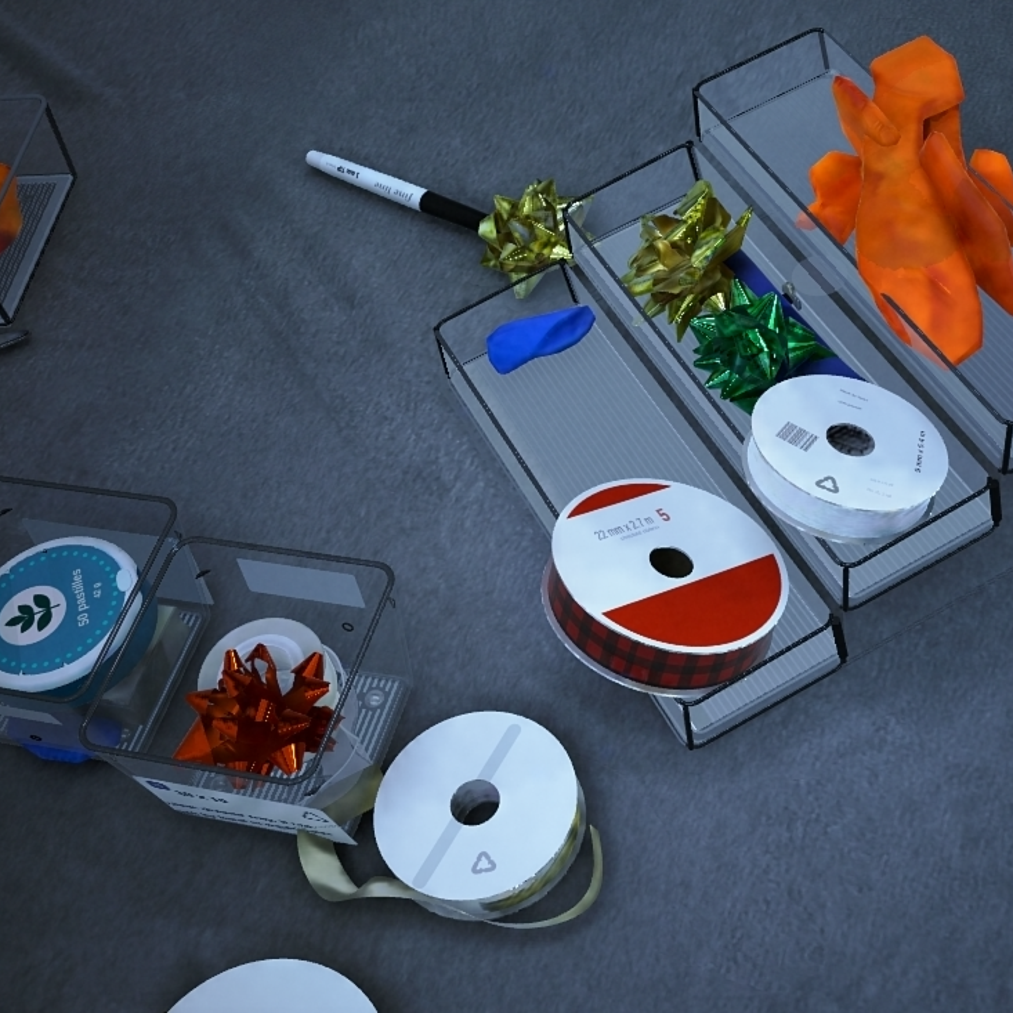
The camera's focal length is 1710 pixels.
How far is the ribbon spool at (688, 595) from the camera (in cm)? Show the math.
Real size ~ 9.4 cm
Edge pixels: (551, 550), (775, 625)
Size in the image = sqrt((775 - 551)**2 + (625 - 550)**2) = 236 px
Depth = focal length * real size / size in the image = 1710 * 9.4 / 236 = 68.1 cm
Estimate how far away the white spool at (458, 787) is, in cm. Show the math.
Real size ~ 8.1 cm
Edge pixels: (441, 916), (469, 713)
Size in the image = sqrt((469 - 441)**2 + (916 - 713)**2) = 205 px
Depth = focal length * real size / size in the image = 1710 * 8.1 / 205 = 67.6 cm
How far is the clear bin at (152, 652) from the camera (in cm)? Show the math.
Real size ~ 11.7 cm
Edge pixels: (114, 656), (403, 710)
Size in the image = sqrt((403 - 114)**2 + (710 - 656)**2) = 294 px
Depth = focal length * real size / size in the image = 1710 * 11.7 / 294 = 68.1 cm
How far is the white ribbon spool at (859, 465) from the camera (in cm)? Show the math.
Real size ~ 7.7 cm
Edge pixels: (752, 429), (936, 491)
Size in the image = sqrt((936 - 752)**2 + (491 - 429)**2) = 194 px
Depth = focal length * real size / size in the image = 1710 * 7.7 / 194 = 67.9 cm
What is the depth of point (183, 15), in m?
1.06
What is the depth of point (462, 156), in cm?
94.4
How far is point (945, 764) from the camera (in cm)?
68.0
